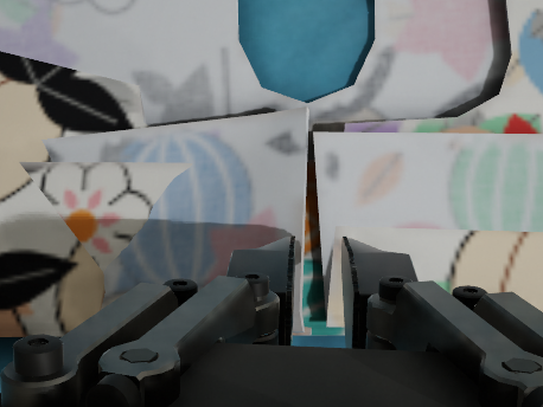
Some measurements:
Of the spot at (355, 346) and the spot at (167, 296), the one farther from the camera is the spot at (355, 346).
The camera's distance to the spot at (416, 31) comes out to 29 centimetres.
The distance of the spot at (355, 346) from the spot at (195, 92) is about 13 centimetres.
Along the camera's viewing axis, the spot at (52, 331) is 27 centimetres out.
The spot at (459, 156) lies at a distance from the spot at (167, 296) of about 13 centimetres.
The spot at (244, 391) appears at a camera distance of 14 centimetres.
